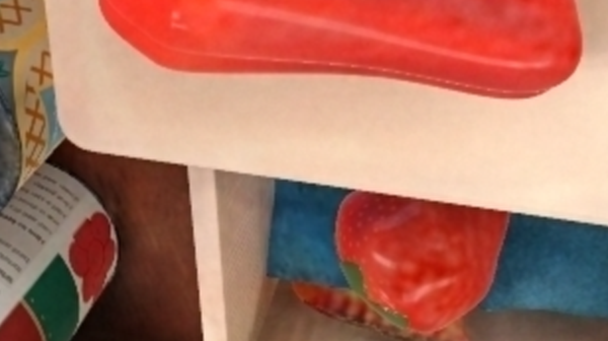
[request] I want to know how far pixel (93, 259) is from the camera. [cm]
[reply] 29.9 centimeters.
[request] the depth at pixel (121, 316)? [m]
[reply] 0.336 meters.
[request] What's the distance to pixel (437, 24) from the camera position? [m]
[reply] 0.106 meters.
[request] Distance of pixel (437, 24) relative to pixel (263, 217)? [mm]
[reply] 142 millimeters.
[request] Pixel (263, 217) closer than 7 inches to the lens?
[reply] No.
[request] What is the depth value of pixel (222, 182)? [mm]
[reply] 198 millimeters.
